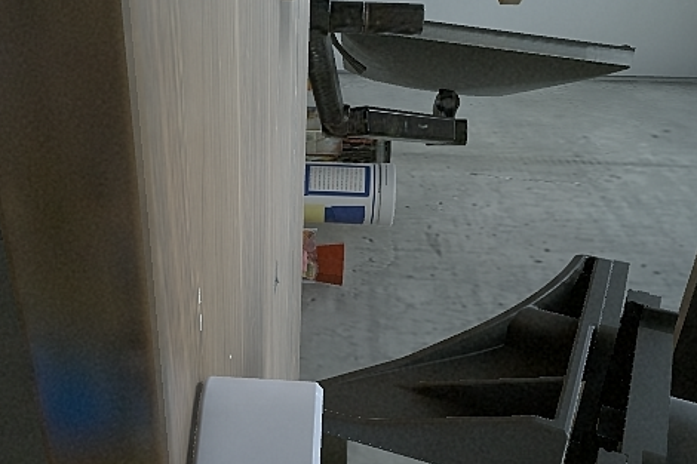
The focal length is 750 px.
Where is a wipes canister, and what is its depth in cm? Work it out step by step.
Location: (370, 196)
Edges: (349, 223), (350, 163)
Size in pixels = √((350 − 349)² + (223 − 163)²) = 60 px
Physical size ≈ 10.0 cm
Depth = focal length × physical size ÷ size in pixels = 750 × 10.0 ÷ 60 = 125.0 cm
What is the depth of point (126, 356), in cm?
12.9
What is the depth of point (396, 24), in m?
0.86
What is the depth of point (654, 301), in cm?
24.5
